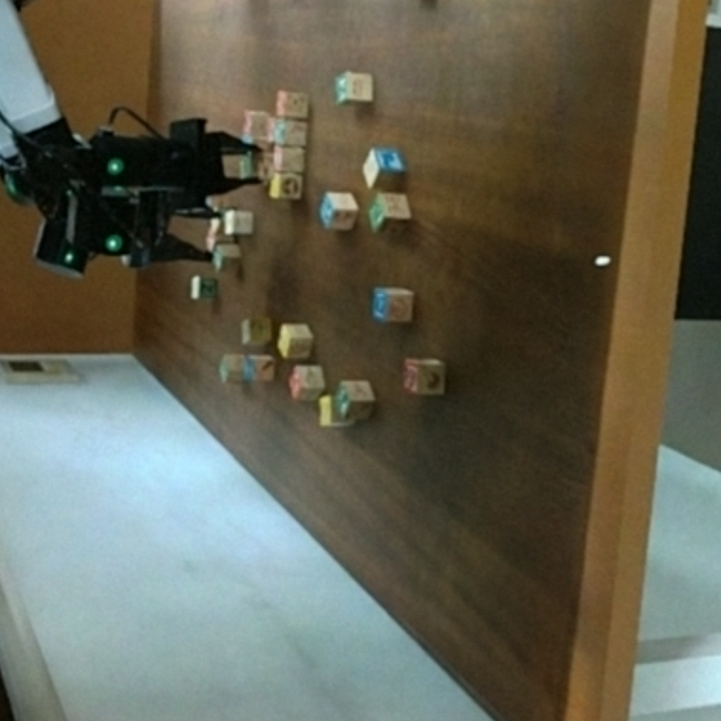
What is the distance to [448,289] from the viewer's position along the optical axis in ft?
4.110

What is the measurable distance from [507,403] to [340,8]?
601 mm

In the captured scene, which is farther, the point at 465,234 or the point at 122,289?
the point at 122,289

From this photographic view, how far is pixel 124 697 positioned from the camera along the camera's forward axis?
115.8 centimetres

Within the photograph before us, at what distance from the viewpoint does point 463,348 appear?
1223 millimetres

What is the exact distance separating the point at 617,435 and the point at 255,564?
2.029ft

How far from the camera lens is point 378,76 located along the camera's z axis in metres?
1.413

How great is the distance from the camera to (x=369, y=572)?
1.432m

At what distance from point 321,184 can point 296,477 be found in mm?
363

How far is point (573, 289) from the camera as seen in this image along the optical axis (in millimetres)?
1043

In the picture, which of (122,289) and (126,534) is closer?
(126,534)

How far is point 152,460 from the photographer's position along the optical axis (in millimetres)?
1856

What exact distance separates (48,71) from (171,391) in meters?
0.628

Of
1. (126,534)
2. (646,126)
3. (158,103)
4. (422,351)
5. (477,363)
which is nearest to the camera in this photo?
(646,126)

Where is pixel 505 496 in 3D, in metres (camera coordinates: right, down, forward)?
(0.126, 0.117, 1.149)

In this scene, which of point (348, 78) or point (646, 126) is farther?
point (348, 78)

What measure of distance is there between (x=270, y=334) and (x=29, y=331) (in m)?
0.847

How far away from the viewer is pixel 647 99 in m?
0.948

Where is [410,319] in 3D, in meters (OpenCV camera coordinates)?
(0.051, -0.041, 1.329)

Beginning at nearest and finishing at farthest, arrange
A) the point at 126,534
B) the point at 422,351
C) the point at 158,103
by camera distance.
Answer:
the point at 422,351 → the point at 126,534 → the point at 158,103

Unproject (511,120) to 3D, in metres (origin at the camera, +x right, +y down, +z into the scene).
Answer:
(0.131, -0.209, 1.138)

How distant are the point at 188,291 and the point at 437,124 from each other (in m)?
0.938

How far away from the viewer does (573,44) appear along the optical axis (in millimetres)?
1042
